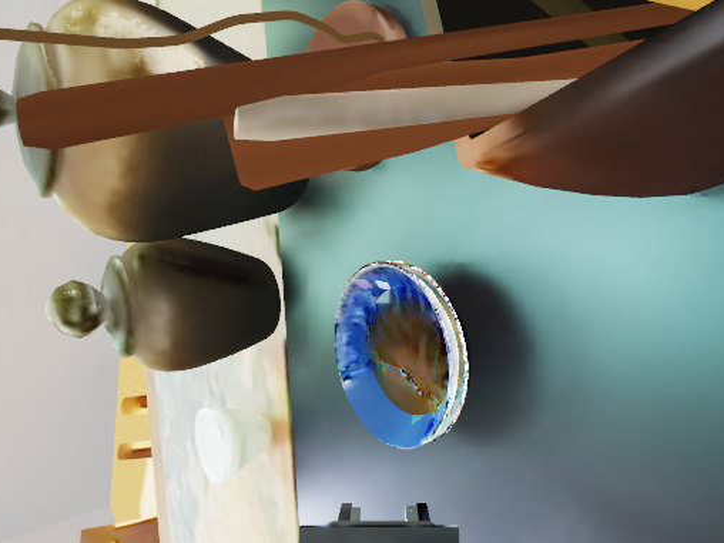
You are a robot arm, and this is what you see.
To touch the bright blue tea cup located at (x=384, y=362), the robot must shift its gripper 0.1 centimetres to the left, 3.3 centimetres up and 8.1 centimetres forward.
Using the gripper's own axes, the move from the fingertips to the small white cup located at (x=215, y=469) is 12.8 centimetres to the left, 8.5 centimetres down and 19.9 centimetres forward.
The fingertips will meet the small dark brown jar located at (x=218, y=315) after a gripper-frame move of 10.5 centimetres to the left, 4.2 centimetres up and 15.4 centimetres forward.
